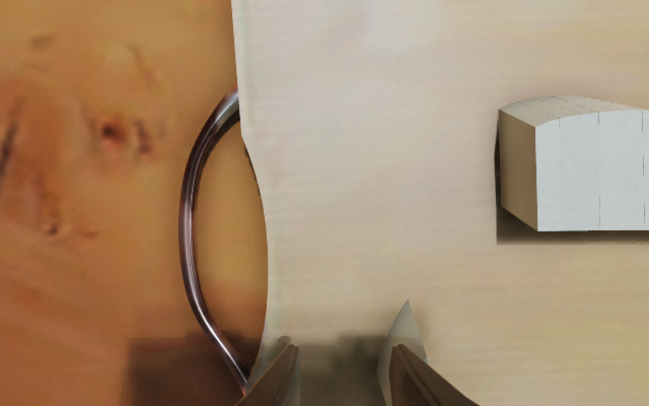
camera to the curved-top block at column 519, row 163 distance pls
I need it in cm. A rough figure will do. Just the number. 16
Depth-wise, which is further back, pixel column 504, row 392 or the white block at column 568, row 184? pixel column 504, row 392
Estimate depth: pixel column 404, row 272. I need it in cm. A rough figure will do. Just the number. 18
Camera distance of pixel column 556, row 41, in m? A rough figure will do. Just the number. 0.17
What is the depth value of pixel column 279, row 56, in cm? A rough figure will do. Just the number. 17
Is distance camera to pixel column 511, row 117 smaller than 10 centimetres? No
